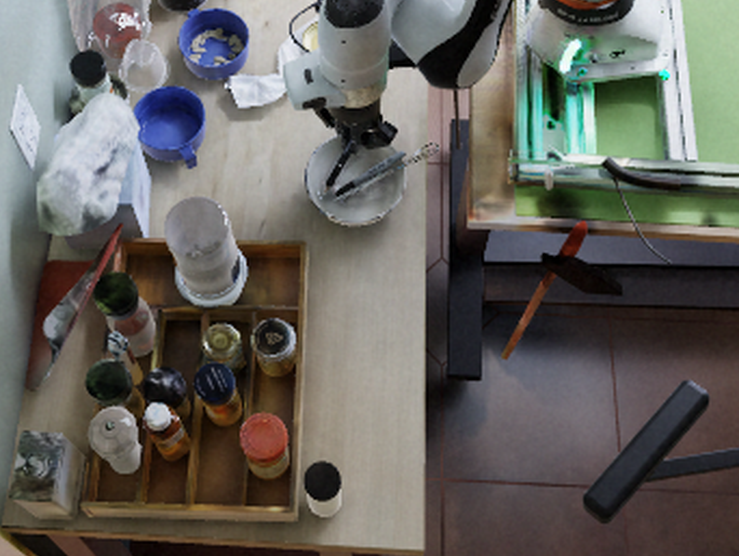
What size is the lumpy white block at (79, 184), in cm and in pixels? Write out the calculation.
Real size ≈ 18.9 cm
Edge pixels: (65, 235), (106, 93)
Size in the image = √((106 - 65)² + (235 - 93)²) = 148 px
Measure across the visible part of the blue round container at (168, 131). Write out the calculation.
Real size ≈ 11.8 cm
Edge pixels: (168, 86), (168, 162)
Size in the image = 162 - 86 = 76 px
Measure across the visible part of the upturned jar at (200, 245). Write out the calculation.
Real size ≈ 7.7 cm
Edge pixels: (173, 255), (233, 235)
Size in the image = √((233 - 173)² + (255 - 235)²) = 63 px
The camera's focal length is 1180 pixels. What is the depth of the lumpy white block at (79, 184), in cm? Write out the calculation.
Distance = focal length · real size / size in the image = 1180 · 18.9 / 148 = 150.7 cm
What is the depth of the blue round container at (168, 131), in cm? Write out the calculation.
Distance = focal length · real size / size in the image = 1180 · 11.8 / 76 = 183.2 cm
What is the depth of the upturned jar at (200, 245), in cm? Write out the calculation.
Distance = focal length · real size / size in the image = 1180 · 7.7 / 63 = 144.2 cm
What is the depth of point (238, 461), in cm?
149.7
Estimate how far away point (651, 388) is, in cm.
245.5
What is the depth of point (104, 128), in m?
1.523
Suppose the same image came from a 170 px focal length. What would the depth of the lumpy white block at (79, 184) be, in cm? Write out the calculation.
Distance = focal length · real size / size in the image = 170 · 18.9 / 148 = 21.7 cm
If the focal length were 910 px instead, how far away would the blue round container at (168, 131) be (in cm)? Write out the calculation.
Distance = focal length · real size / size in the image = 910 · 11.8 / 76 = 141.3 cm
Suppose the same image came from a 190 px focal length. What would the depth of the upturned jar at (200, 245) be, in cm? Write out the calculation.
Distance = focal length · real size / size in the image = 190 · 7.7 / 63 = 23.2 cm
